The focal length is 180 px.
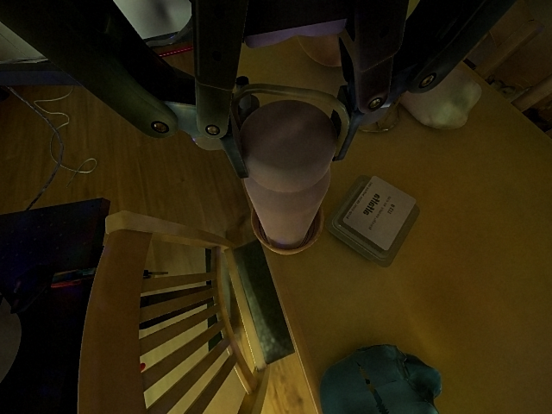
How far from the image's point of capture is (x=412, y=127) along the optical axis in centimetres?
46.5

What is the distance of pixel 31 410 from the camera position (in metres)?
0.251

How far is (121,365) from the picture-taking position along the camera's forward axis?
24.0 cm

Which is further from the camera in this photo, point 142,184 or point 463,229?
point 142,184

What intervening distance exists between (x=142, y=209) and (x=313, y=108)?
1.454 m

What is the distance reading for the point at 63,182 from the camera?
1316 mm

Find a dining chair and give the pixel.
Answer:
[118, 373]

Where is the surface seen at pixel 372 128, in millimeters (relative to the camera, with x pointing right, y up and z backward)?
(254, 206, -468)

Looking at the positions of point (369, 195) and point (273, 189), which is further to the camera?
point (369, 195)

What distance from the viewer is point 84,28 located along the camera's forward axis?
44mm

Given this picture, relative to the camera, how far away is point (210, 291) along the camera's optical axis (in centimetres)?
49.9

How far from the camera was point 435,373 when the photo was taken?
9.09 inches

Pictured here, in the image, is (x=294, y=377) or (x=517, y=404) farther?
(x=294, y=377)

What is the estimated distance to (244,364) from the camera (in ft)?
1.615

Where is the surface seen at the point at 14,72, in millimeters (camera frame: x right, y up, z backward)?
(-421, 216, -284)

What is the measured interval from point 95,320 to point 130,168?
1464 millimetres

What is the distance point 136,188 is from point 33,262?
44.40 inches

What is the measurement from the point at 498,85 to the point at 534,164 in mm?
1333
